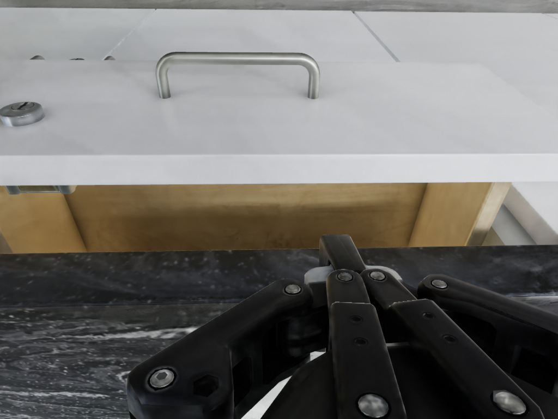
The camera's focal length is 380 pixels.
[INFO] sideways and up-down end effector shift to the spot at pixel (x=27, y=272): left by 162 millimeters, down by 26 millimeters
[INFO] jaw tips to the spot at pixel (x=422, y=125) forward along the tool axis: 76 millimeters
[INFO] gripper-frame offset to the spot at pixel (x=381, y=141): right by 36 millimeters, up by 42 millimeters, forward by 58 millimeters
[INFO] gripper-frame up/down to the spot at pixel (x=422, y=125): up by 49 millimeters
